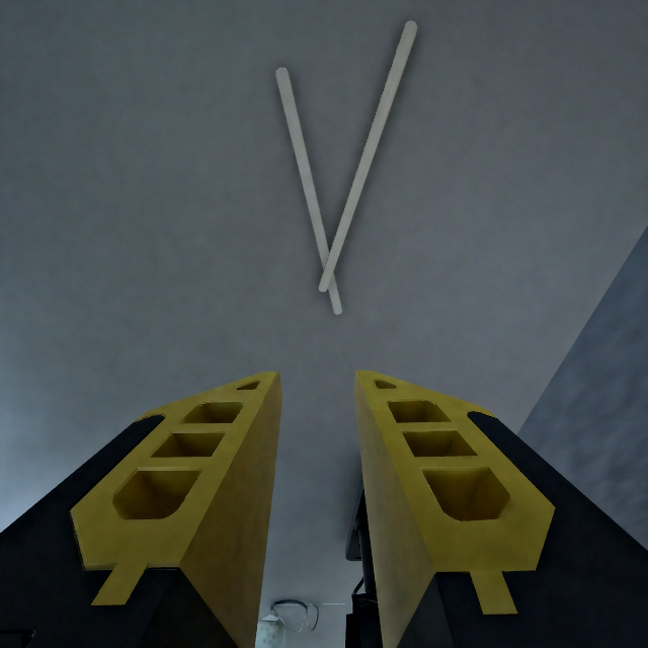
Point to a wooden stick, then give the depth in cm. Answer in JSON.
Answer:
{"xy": [343, 223], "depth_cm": 18.3}

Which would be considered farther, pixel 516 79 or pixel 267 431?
pixel 516 79

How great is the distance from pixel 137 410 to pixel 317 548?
31.8 cm

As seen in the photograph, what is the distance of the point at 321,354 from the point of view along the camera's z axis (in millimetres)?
241

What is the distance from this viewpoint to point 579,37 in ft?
0.473

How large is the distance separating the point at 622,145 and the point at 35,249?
350mm

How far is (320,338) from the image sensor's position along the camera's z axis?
0.233 m

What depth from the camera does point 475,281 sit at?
0.210m

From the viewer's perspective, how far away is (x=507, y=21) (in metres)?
0.140

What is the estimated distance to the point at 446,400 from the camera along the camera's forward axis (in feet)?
0.233

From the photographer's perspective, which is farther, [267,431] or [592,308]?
[592,308]

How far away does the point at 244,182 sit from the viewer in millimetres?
174

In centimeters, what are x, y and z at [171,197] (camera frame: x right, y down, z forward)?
(-8.8, -7.3, 17.7)

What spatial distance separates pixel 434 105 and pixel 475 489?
17.8cm

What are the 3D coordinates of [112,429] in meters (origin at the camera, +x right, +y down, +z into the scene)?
(-0.195, 0.098, 0.281)

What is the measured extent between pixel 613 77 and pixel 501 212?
7.4 cm

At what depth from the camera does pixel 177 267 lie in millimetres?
200

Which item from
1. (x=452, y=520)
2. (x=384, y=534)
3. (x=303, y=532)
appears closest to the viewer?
(x=452, y=520)
